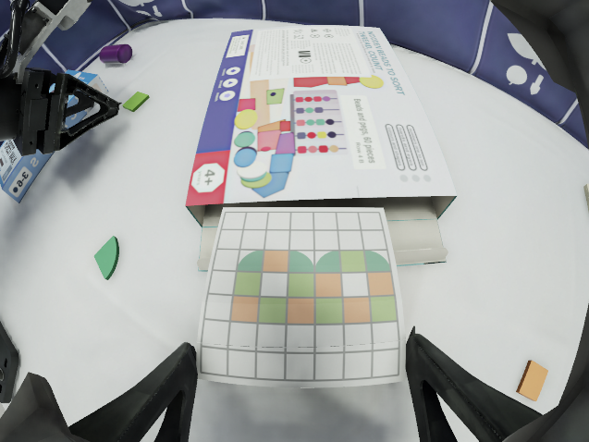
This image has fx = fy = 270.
- How far from the camera would you say the spot at (488,301) is? A rough figure will do.
- Around 0.15 meters
- How far off is the purple cylinder at (126,50) from the spot at (401,70)? A rough figure will do.
- Around 0.37 meters
- Quick one: depth of the pattern card at (295,280)? A rough figure will do.
- Around 0.11 meters
